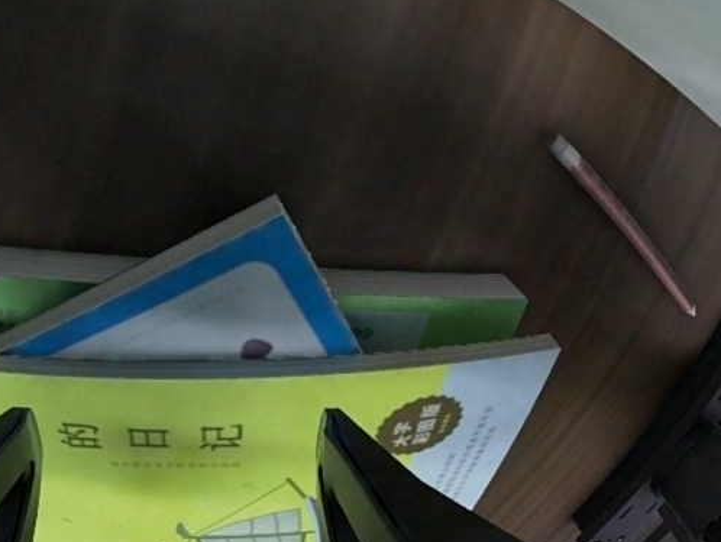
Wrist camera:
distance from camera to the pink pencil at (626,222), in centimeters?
21.9
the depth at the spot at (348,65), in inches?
6.2
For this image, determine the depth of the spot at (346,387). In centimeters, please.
16.1
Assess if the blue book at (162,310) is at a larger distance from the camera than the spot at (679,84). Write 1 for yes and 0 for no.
0
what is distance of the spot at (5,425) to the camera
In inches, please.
3.1
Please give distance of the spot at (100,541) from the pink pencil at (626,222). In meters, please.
0.265
